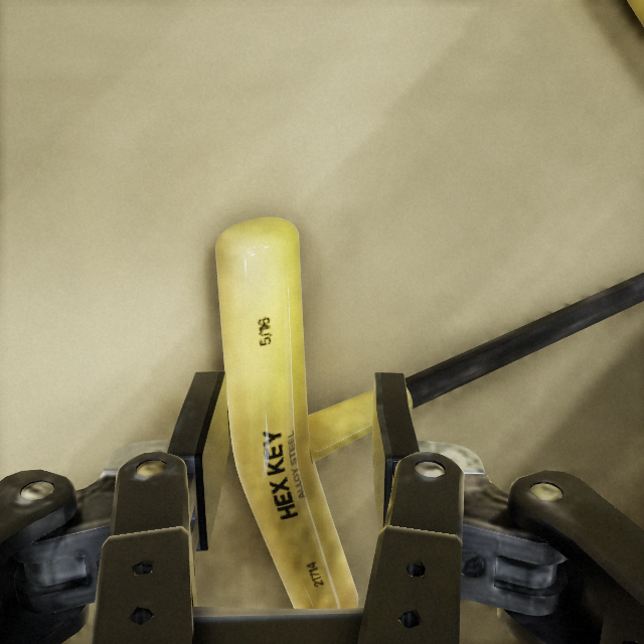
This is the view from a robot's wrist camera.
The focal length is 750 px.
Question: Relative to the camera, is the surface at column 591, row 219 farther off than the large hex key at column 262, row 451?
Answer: yes

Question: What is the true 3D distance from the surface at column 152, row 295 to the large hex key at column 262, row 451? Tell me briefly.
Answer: Around 48 mm.

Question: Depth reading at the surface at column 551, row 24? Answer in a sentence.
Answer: It's about 212 mm away.

